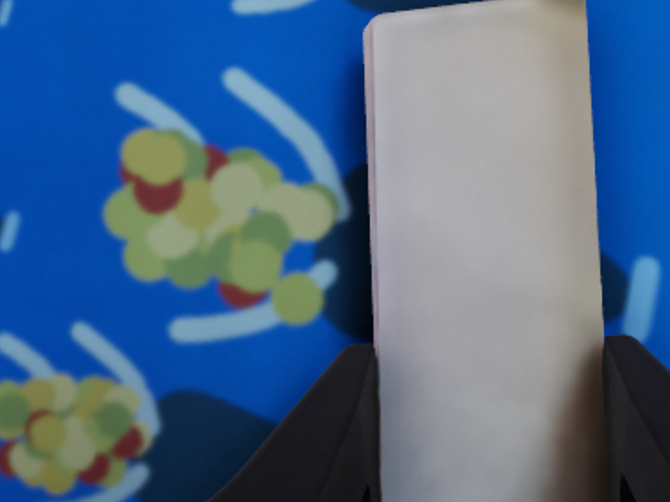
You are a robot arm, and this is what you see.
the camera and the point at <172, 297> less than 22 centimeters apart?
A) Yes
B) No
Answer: A) Yes
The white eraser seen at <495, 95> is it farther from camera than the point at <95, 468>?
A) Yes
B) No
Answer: B) No
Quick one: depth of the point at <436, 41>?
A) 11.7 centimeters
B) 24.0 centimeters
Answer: A) 11.7 centimeters
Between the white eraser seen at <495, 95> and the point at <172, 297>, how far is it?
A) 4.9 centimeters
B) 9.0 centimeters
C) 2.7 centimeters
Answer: A) 4.9 centimeters
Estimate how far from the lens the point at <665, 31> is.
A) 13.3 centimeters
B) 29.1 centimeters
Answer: A) 13.3 centimeters
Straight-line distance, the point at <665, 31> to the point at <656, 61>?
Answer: 0.4 centimeters
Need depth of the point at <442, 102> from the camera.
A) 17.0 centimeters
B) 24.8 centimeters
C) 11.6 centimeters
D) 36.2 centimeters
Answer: C) 11.6 centimeters
